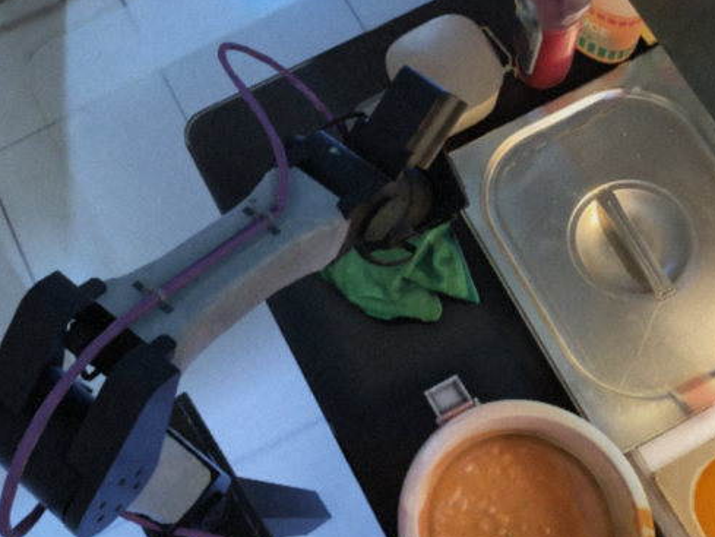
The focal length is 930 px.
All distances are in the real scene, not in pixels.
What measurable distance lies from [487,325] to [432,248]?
0.097m

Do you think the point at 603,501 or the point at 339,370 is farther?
the point at 339,370

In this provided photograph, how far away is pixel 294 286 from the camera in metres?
0.962

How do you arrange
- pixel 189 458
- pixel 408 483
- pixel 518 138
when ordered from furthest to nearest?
pixel 518 138 → pixel 408 483 → pixel 189 458

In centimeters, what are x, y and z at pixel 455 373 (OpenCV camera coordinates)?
(9.7, 10.5, 92.3)

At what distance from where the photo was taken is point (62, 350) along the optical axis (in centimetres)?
53.7

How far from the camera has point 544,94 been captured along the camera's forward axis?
0.989m

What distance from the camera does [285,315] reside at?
95.5 cm

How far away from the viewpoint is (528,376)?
0.915 meters

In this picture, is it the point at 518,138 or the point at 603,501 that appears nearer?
the point at 603,501

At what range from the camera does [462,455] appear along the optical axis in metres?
0.881

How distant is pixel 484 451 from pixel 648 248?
0.259m

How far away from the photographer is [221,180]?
1000 mm

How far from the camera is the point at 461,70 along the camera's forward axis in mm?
933

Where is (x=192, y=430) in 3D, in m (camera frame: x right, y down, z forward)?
(-0.160, 0.157, 0.896)

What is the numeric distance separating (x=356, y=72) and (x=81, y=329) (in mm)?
601

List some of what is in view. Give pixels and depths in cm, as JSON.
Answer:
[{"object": "covered tray", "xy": [572, 123], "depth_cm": 95.9}, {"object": "bottle", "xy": [541, 29], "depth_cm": 86.7}, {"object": "steel tray lid", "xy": [633, 226], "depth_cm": 92.9}]

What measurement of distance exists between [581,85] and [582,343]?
0.271 metres
